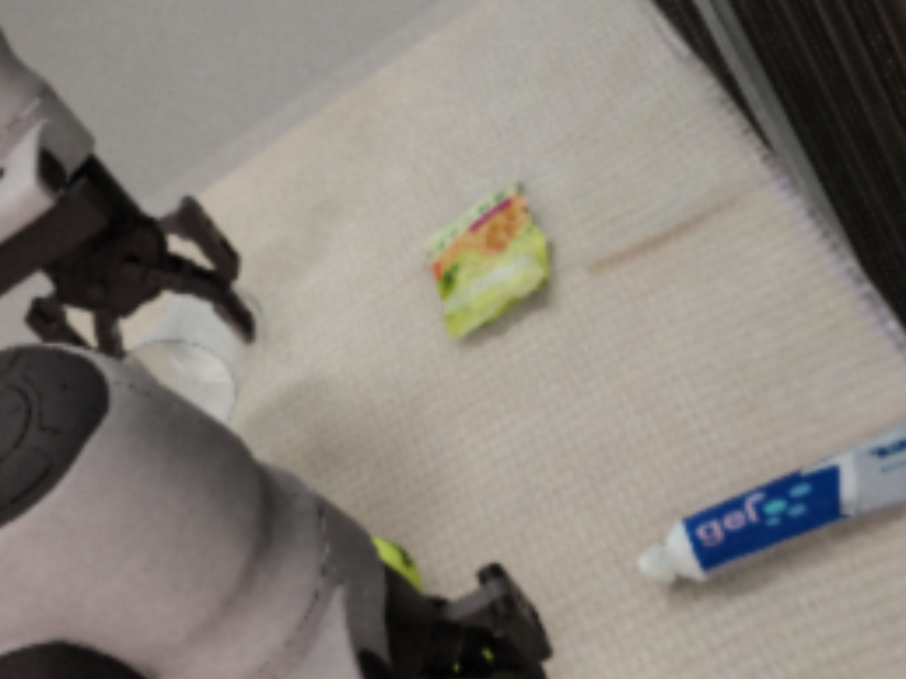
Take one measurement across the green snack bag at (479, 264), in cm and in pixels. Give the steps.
Physical size ~ 8.8 cm
Endpoints: (437, 293), (536, 227)
Size in the image = sqrt((536 - 437)**2 + (293 - 227)**2) = 119 px
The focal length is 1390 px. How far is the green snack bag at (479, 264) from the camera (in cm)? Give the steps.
Depth = focal length * physical size / size in the image = 1390 * 8.8 / 119 = 102.8 cm
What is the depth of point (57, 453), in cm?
41.0
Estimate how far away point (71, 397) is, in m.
0.423
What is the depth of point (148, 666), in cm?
46.9
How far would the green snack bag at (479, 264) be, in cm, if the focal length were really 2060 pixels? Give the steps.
Depth = focal length * physical size / size in the image = 2060 * 8.8 / 119 = 152.3 cm
